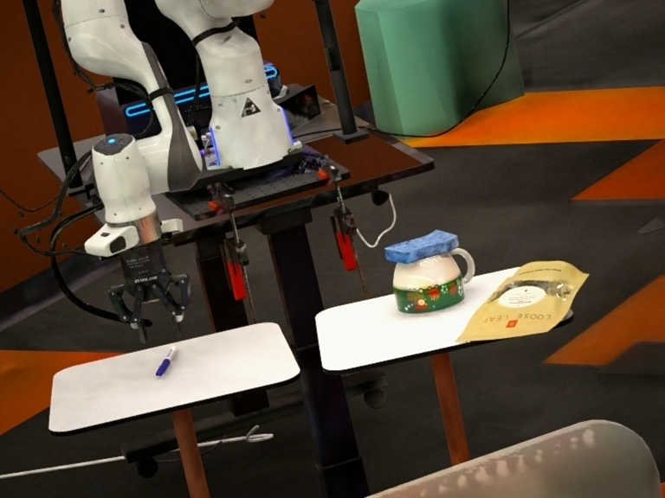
**I want to know how far the surface at (562, 450) is from the camera. Reply in plain English.**
Somewhere near 3.15 m.

**In this photo, does the blue sponge near (409, 248) lie less than 8.1 m from the point the shot was taken from?**
Yes

**Given the surface at (170, 475) and the yellow bag near (509, 312), return the one farther from the camera. Reply in plain English.**
The surface at (170, 475), by depth.

